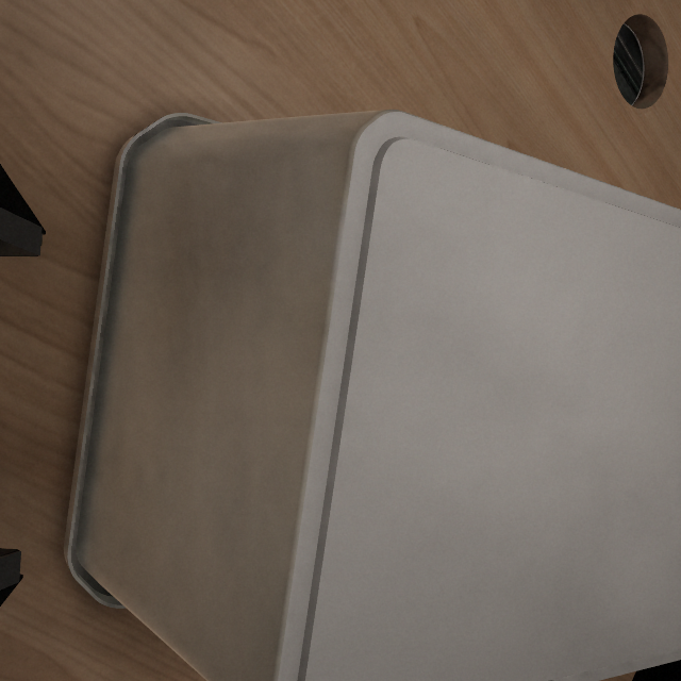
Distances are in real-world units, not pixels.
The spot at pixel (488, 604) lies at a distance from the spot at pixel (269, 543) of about 6.5 cm.
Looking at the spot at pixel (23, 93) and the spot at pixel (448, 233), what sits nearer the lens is the spot at pixel (448, 233).
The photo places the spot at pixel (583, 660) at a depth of 22.1 cm.
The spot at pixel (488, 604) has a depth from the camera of 19.5 cm.
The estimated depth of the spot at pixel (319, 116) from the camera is 18.1 cm.
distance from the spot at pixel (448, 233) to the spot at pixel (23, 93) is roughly 15.1 cm
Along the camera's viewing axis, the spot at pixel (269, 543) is 16.9 cm out.
